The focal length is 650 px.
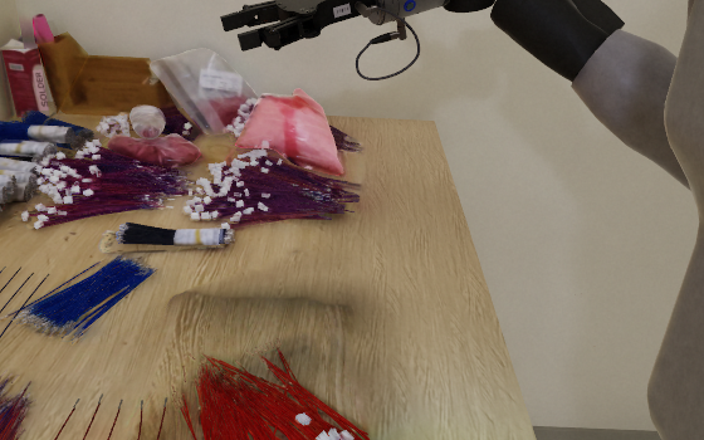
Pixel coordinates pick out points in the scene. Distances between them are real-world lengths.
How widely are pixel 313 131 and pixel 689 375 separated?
68.4 centimetres

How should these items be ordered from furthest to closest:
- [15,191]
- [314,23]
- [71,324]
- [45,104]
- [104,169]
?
[45,104] > [104,169] > [15,191] > [314,23] > [71,324]

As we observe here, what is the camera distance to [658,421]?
374mm

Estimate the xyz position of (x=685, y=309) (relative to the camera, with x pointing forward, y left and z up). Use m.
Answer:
(0.347, -0.178, -0.048)

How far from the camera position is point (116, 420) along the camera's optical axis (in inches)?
19.40

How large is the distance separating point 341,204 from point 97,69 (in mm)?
535

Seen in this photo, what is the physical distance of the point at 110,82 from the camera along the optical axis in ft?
3.51

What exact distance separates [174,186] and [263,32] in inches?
11.94

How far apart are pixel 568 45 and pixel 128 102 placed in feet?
2.35

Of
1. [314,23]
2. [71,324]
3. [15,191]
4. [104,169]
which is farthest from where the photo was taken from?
[104,169]

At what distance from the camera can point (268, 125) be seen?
3.063ft

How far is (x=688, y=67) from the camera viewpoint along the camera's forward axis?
318 mm

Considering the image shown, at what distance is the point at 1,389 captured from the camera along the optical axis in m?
0.51

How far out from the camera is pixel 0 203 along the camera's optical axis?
2.459 ft

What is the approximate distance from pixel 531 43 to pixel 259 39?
0.28m

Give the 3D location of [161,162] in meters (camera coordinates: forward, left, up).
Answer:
(0.884, 0.259, 0.078)

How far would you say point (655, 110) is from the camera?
613 millimetres

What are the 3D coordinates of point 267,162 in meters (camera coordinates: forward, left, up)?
(0.916, 0.120, 0.081)

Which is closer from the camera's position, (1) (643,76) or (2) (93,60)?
(1) (643,76)

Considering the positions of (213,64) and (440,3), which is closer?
(440,3)

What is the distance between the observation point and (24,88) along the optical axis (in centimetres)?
101.9

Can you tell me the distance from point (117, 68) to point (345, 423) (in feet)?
2.64
